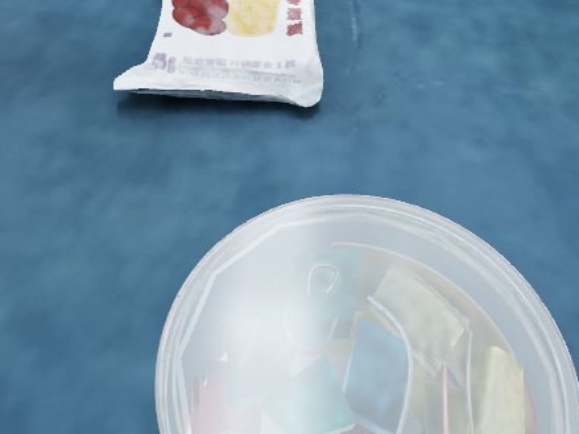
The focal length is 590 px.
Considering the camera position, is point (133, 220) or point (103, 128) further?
point (103, 128)

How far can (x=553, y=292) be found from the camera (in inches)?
9.29

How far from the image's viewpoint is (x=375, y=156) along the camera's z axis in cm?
27.1

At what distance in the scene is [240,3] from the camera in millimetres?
291

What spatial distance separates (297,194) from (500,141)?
108 millimetres

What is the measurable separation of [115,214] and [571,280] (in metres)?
0.187

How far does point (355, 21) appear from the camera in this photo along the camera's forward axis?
33.3 cm

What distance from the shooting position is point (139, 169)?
254mm

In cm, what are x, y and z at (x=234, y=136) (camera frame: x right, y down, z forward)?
(-2.5, -3.7, 27.0)

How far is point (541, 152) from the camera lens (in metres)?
0.283

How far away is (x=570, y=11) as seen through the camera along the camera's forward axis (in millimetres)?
362

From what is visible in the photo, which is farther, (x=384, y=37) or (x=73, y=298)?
(x=384, y=37)

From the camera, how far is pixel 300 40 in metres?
0.278

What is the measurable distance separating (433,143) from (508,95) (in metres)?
0.061

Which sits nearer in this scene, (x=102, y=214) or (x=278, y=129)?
(x=102, y=214)

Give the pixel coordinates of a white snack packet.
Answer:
(234, 57)

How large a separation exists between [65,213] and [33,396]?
7.3 cm

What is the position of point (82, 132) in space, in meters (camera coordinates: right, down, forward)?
(-0.092, -0.038, 0.263)
